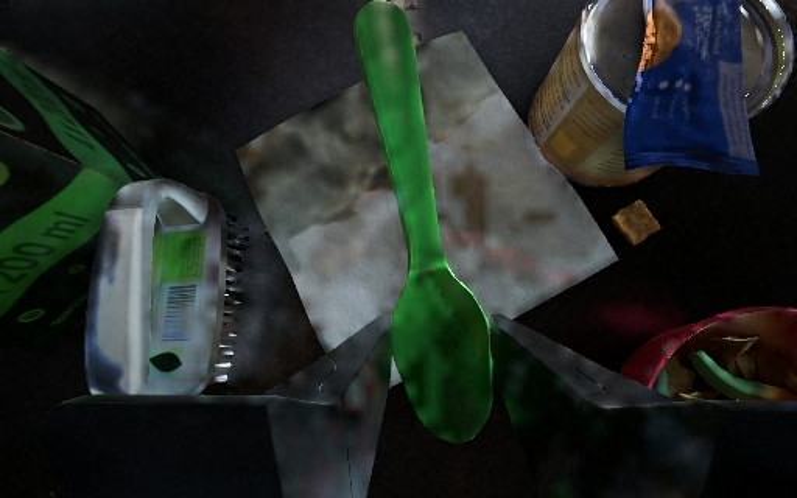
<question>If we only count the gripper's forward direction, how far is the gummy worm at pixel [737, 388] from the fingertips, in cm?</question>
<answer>2.9 centimetres in the pointing direction.</answer>
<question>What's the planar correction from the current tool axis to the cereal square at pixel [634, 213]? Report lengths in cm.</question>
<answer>The sideways and vertical offset from the gripper's axis to the cereal square at pixel [634, 213] is 11.6 centimetres to the right and 2.7 centimetres up.</answer>
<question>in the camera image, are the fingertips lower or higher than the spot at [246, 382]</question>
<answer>In the camera image, the fingertips appear higher than the spot at [246, 382].</answer>
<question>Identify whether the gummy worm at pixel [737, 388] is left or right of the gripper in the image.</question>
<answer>Should be right.</answer>
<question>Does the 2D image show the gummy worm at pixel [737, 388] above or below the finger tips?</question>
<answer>In the 2D image, the gummy worm at pixel [737, 388] is below the finger tips.</answer>
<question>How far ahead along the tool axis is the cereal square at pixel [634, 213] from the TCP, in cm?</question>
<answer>About 8.7 centimetres along the axis.</answer>
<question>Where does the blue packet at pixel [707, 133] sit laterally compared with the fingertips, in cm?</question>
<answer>9.7 centimetres to the right to line up with the blue packet at pixel [707, 133].</answer>
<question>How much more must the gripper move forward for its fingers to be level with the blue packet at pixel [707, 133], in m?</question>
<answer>0.030 metres forward.</answer>
